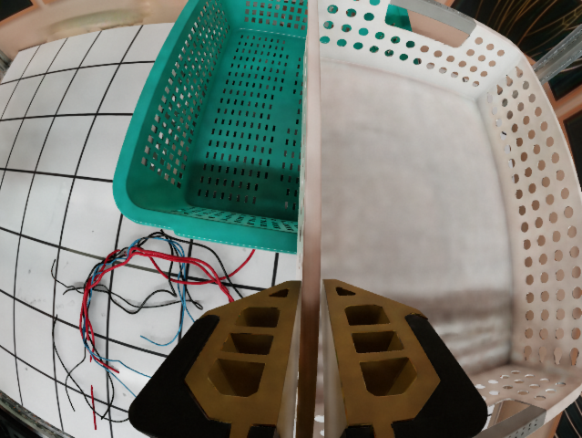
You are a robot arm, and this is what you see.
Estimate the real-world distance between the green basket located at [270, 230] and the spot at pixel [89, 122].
Roughly 34.4 centimetres in a straight line.

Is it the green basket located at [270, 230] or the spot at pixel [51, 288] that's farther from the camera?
That would be the spot at pixel [51, 288].

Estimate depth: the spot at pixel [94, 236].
Estimated at 28.5 centimetres.

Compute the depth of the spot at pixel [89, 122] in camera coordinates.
Estimated at 31.1 centimetres.

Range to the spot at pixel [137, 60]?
Roughly 33.6 centimetres.

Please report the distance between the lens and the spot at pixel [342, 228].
It's 17.3 centimetres away.

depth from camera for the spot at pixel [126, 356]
It's about 26.3 centimetres away.

